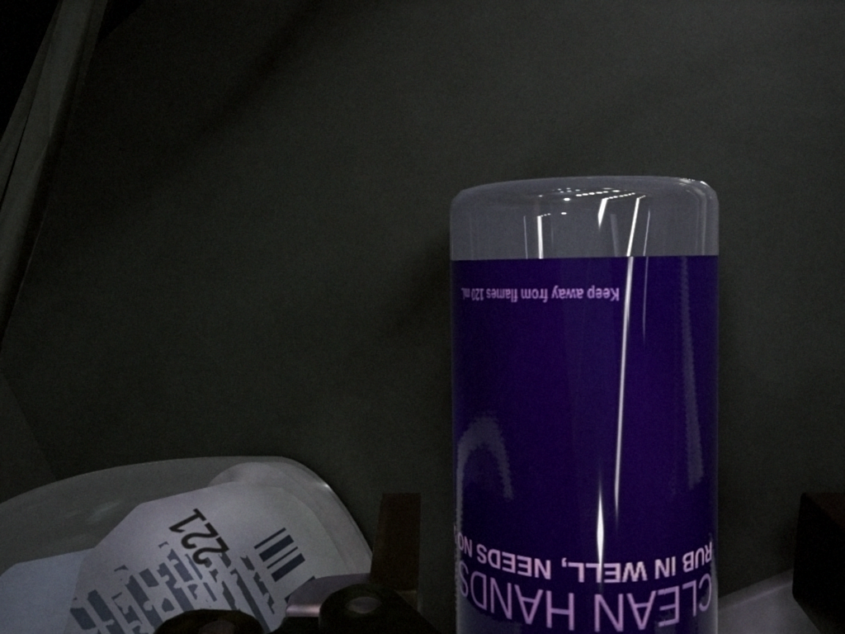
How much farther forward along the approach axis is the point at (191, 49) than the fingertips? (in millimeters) About 66 mm.
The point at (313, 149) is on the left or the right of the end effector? Left, judging by the image.
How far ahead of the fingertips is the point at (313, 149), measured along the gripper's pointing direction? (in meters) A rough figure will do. Roughly 0.05 m.
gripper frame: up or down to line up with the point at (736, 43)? It's up in the gripper's frame.
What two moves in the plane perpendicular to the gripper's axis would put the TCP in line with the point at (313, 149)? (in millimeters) To center the point at (313, 149) on the tool axis, the gripper moves 60 mm to the left and 70 mm up.
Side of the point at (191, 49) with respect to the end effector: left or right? From what I can see, left.
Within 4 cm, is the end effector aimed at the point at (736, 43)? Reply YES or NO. NO
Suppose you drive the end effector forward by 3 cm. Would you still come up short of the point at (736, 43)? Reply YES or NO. NO
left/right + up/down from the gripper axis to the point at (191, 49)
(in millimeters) Shift 91 mm to the left and 94 mm up.
